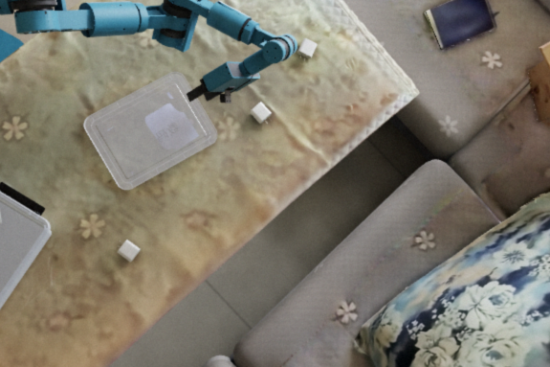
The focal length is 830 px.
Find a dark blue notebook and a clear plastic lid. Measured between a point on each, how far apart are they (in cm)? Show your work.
Dark blue notebook: at (465, 20), depth ≈ 282.0 cm
Clear plastic lid: at (152, 124), depth ≈ 227.6 cm
Gap in the image plane ≈ 101.2 cm
Depth gap = 282.0 - 227.6 = 54.4 cm
Total distance = sqrt(gap in the image plane^2 + depth gap^2) = sqrt(101.2^2 + 54.4^2) = 114.9 cm
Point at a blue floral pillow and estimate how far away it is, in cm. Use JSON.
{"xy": [484, 298], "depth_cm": 240.5}
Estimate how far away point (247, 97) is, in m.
2.335
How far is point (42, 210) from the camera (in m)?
2.105
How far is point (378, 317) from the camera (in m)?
2.556
